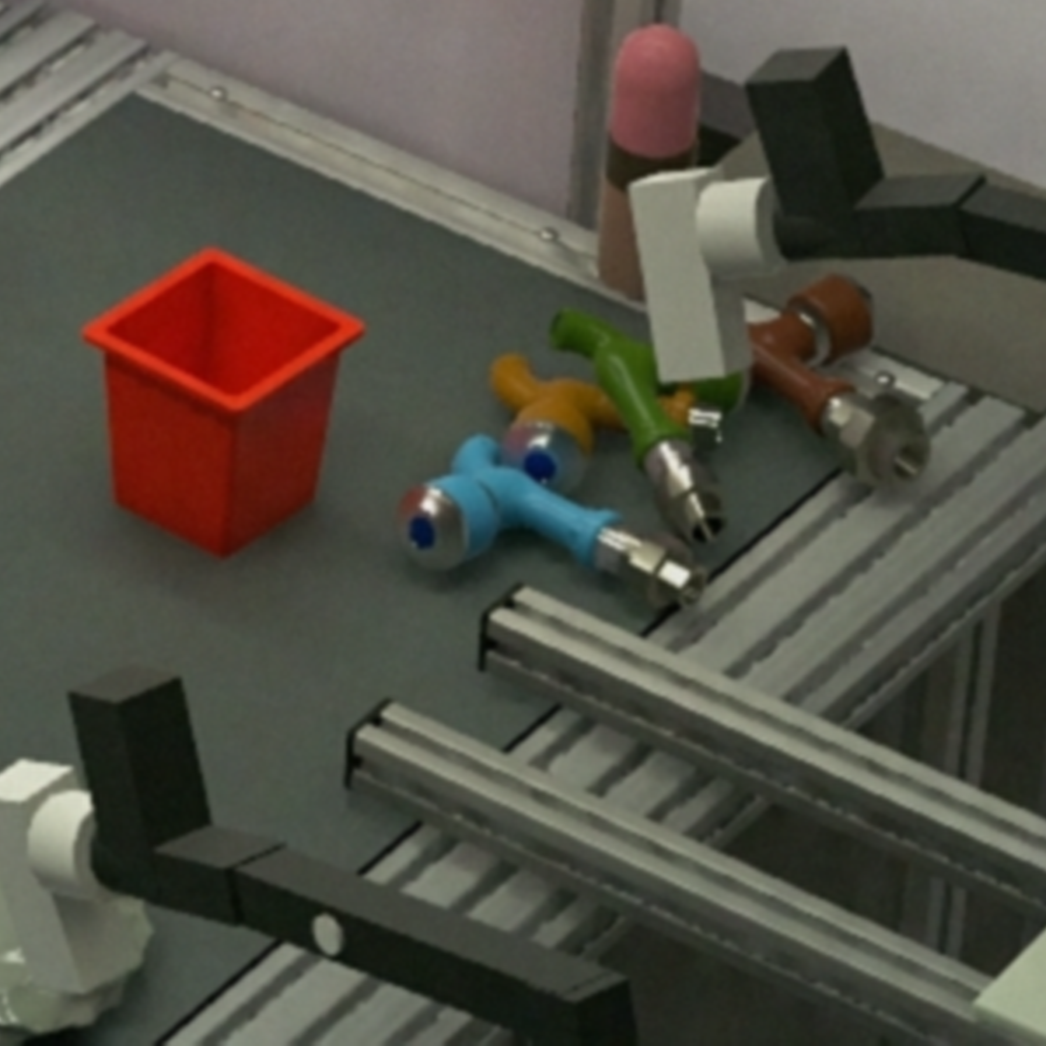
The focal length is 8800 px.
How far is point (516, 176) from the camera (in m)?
4.124
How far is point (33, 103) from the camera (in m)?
4.176
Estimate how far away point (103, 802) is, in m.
3.207
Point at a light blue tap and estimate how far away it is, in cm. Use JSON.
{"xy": [470, 509], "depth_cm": 385.5}
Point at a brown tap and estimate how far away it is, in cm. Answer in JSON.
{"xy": [872, 446], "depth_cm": 392.8}
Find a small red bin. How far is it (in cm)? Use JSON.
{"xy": [225, 421], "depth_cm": 382.6}
